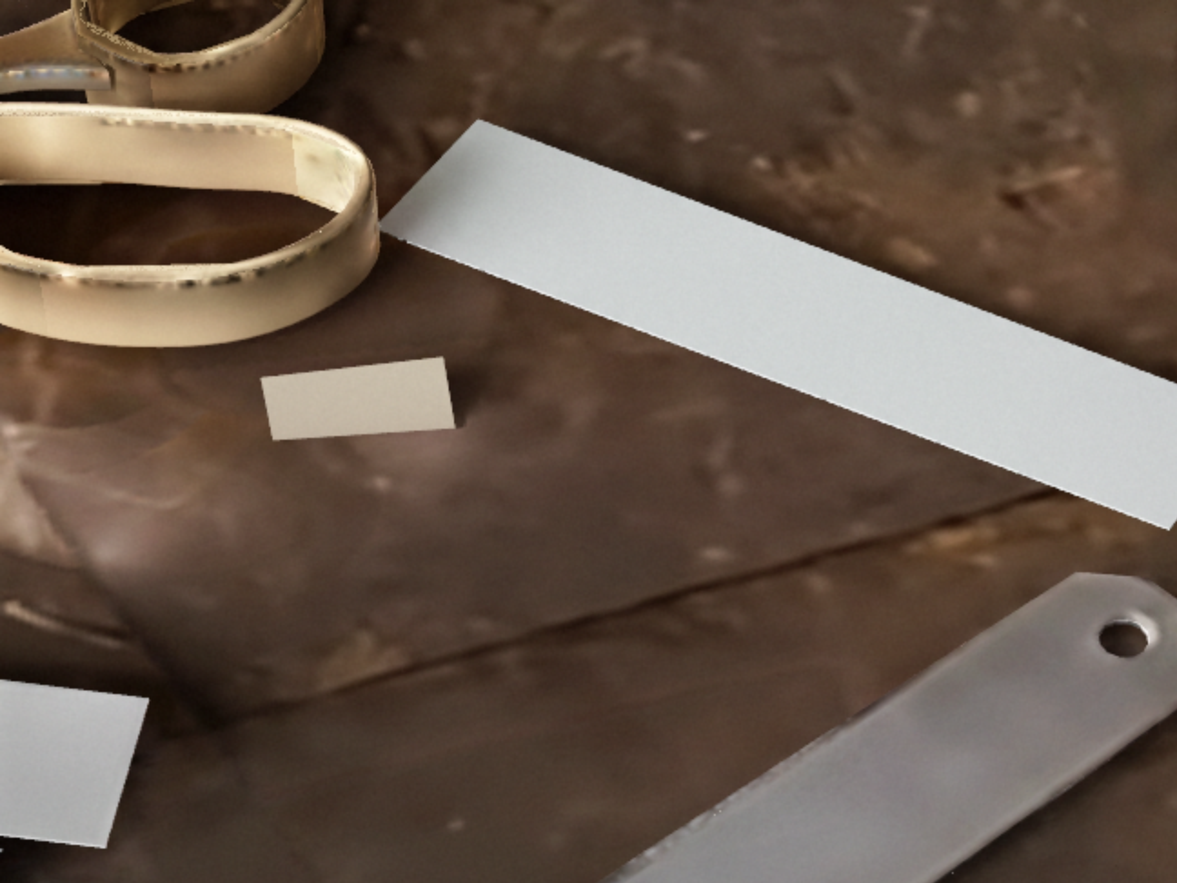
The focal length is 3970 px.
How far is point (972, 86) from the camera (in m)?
0.555
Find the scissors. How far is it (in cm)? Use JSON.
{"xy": [217, 97], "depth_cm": 54.5}
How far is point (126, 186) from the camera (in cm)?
54.3
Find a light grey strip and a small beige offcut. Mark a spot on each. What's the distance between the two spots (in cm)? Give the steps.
Light grey strip: pixel (1121, 438), depth ≈ 50.2 cm
Small beige offcut: pixel (302, 406), depth ≈ 50.9 cm
Difference across the image ≈ 10.4 cm
Depth difference = 50.9 - 50.2 = 0.7 cm
Straight-line distance = sqrt(difference across the image^2 + depth difference^2) = sqrt(10.4^2 + 0.7^2) = 10.4 cm
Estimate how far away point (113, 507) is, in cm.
50.1
